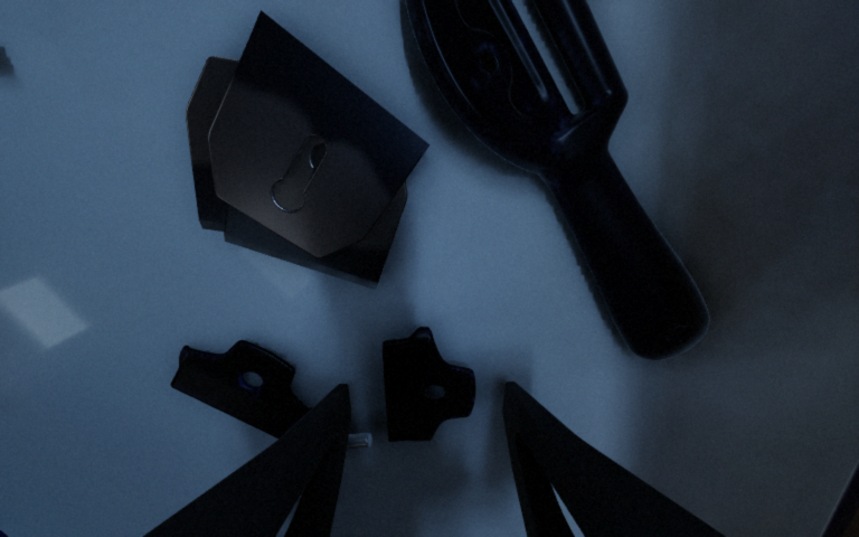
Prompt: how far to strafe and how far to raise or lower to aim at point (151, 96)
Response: left by 0.067 m, then up by 0.090 m

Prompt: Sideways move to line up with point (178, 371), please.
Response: left by 0.084 m

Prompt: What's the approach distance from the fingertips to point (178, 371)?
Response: 0.005 m

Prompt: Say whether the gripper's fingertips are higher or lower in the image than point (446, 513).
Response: higher

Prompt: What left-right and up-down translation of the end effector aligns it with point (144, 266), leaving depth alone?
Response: left by 0.085 m, then up by 0.044 m

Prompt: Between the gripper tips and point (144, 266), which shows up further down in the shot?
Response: the gripper tips

